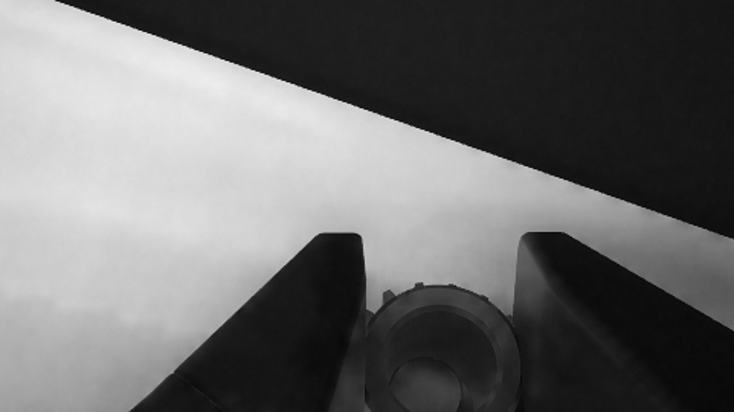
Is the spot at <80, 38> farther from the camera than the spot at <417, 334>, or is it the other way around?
spot at <80, 38>
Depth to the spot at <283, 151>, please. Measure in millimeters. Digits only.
148
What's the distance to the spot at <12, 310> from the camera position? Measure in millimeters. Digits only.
138
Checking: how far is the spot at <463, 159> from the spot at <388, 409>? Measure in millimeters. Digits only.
51
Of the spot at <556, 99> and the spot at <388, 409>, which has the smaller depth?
spot at <388, 409>
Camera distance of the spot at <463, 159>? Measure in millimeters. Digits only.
148
